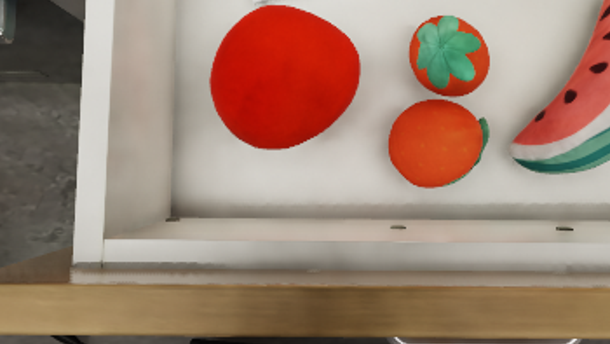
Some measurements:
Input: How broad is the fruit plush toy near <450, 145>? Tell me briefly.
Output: About 53 millimetres.
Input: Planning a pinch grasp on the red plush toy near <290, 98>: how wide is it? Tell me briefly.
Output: 73 millimetres, roughly.
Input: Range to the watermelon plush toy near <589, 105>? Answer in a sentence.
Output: The camera is 251 millimetres from the watermelon plush toy near <589, 105>.
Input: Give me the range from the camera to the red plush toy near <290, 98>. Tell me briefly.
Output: Around 213 millimetres.
